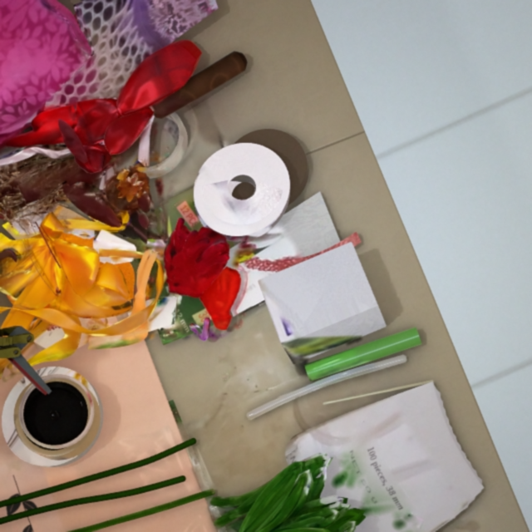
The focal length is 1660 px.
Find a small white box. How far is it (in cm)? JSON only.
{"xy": [332, 305], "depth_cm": 180.5}
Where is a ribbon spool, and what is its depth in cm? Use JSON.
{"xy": [265, 203], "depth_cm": 189.2}
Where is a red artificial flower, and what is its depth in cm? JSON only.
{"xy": [197, 273], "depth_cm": 187.5}
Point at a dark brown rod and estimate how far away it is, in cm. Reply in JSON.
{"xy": [204, 86], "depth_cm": 197.9}
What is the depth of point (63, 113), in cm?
197.9
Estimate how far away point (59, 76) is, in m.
1.982
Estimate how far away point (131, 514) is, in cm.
182.1
